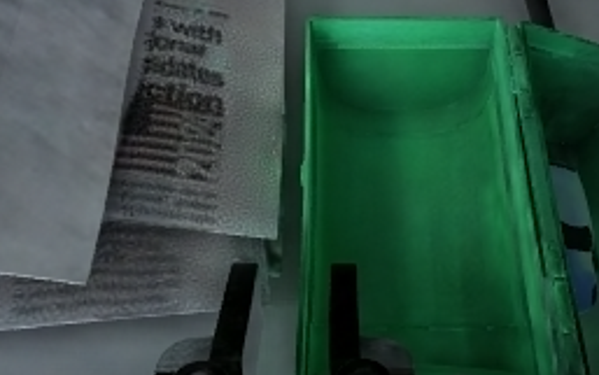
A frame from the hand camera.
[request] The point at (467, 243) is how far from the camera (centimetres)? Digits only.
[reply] 22.9
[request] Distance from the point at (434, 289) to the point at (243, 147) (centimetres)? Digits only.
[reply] 8.4
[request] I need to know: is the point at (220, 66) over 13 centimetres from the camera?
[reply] yes
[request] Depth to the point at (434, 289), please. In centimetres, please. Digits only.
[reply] 22.4
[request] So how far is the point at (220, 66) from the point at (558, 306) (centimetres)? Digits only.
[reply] 14.1
